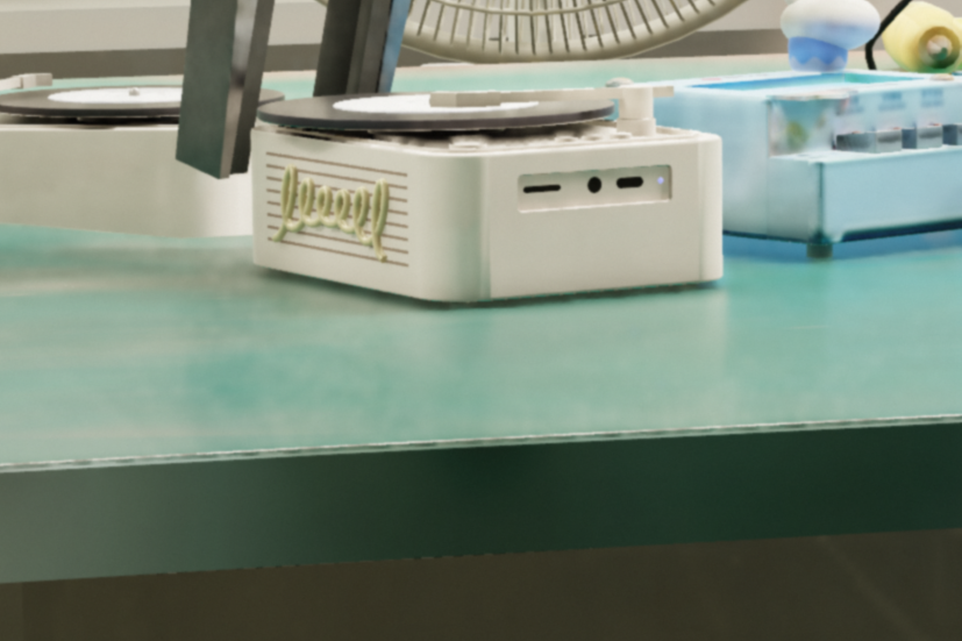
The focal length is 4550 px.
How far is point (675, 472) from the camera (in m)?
1.030
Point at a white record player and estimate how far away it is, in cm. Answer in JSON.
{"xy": [527, 222], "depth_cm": 125.8}
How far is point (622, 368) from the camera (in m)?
1.131
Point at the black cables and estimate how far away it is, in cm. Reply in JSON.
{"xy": [869, 56], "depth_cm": 162.4}
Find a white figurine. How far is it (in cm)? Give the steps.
Position in the image: (834, 22)
Opposite edges: (783, 30), (875, 34)
Apparent size = sqrt((875 - 783)**2 + (34 - 30)**2) = 92 px
True size ~ 3.0 cm
Depth = focal length * true size / apparent size = 4550 * 3.0 / 92 = 148.4 cm
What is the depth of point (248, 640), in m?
1.432
